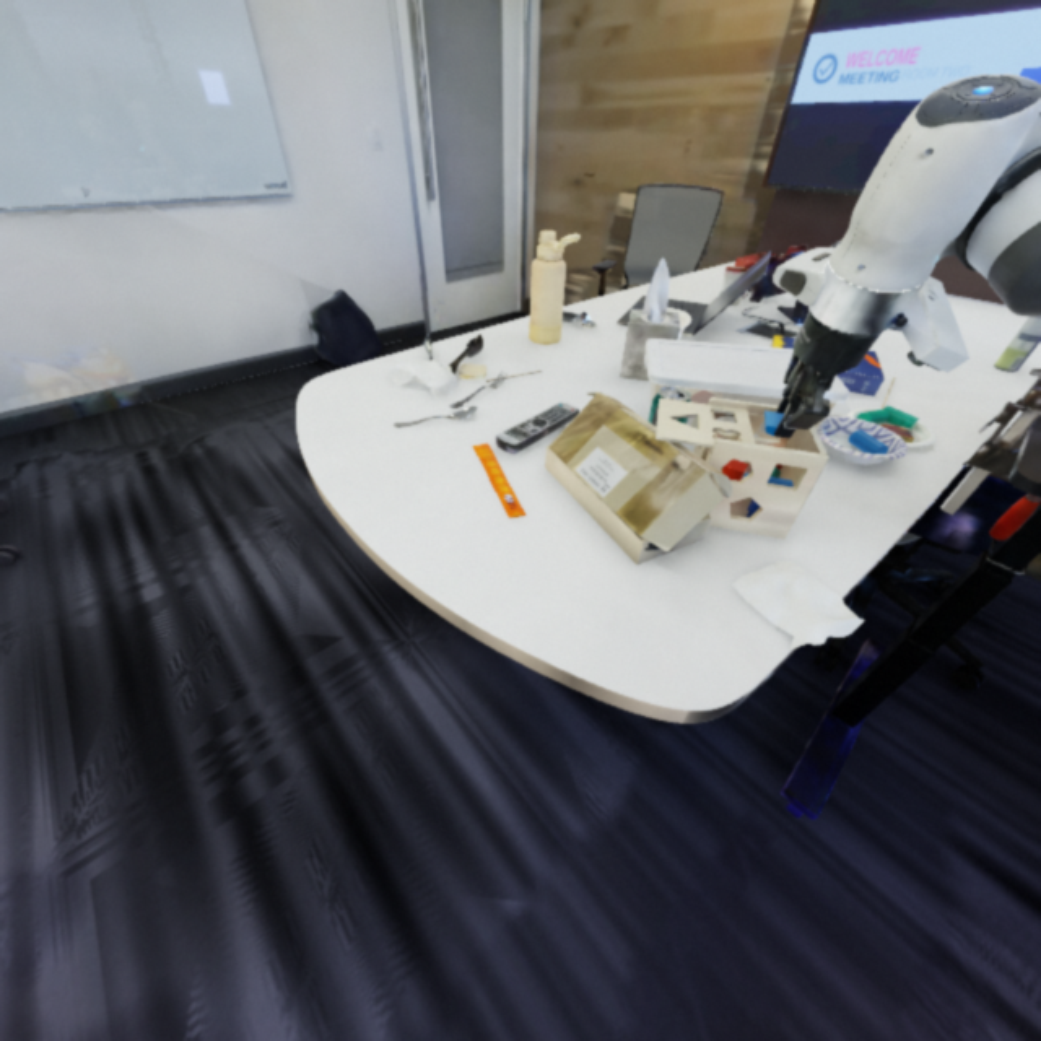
Prompt: The cardboard box at pixel (648, 472) — how wide is it in reality?
Response: The physical width of the cardboard box at pixel (648, 472) comes out to 14.8 cm.

Prompt: For this image, determine the depth of the container at pixel (753, 365).
Response: The container at pixel (753, 365) sits 83.4 cm from the camera.

Prompt: Which of the yellow water bottle at pixel (552, 249) and the white napkin at pixel (809, 612) is the camera farther from?
Response: Given the yellow water bottle at pixel (552, 249) and the white napkin at pixel (809, 612), the farther one from the lens is the yellow water bottle.

